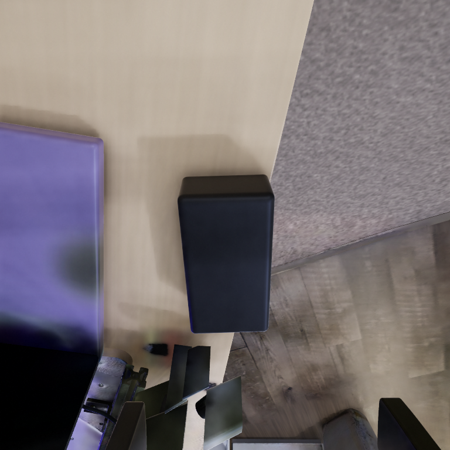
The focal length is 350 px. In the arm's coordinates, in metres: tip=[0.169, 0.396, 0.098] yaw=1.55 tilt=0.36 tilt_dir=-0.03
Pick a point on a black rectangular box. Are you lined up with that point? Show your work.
Black rectangular box: pixel (232, 269)
Spot straight below the gripper: (243, 225)
Gap right in the image: about -0.008 m
Gap up in the image: about -0.042 m
Image right, in the arm's axes = (cos(yaw), sin(yaw)) = (cos(1.55), sin(1.55)) = (0.021, 1.000)
Image up, in the arm's axes = (-sin(yaw), cos(yaw)) = (-1.000, 0.021)
Move = gap right * image right + gap up * image up = -0.008 * (0.021, 1.000) + (-0.042) * (-1.000, 0.021) = (0.042, -0.009) m
New position = tip + move = (0.169, 0.396) + (0.042, -0.009) = (0.211, 0.387) m
Distance to move = sqrt(0.042^2 + (-0.009)^2) = 0.043 m
Lined up (within 0.02 m)? 0.043 >= 0.02, so no
